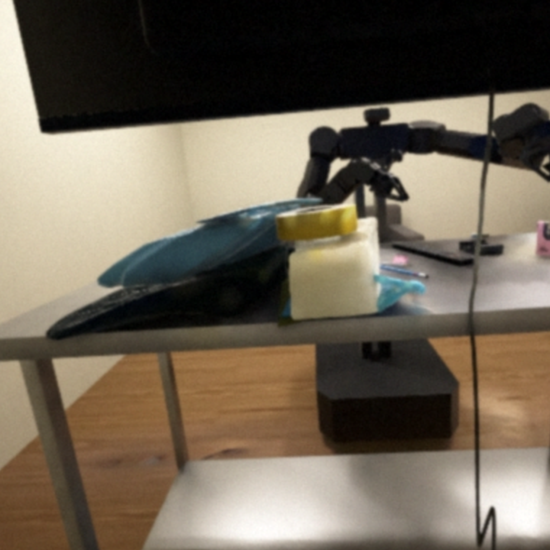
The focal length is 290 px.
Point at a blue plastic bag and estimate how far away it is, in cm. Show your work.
Pixel: (397, 288)
Edges: (380, 292), (425, 288)
Size in pixels = sqrt((425 - 380)^2 + (292 - 288)^2) = 45 px
Real size: about 6.2 cm
Depth = focal length * real size / size in pixels = 290 * 6.2 / 45 = 40.0 cm
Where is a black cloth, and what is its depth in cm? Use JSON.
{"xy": [261, 274], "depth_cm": 54.2}
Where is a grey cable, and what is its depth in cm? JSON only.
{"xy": [481, 213], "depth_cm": 40.8}
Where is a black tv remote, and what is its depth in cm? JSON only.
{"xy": [426, 254], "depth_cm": 72.5}
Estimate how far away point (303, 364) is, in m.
1.853
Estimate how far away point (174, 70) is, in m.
0.476
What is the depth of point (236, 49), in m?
0.450
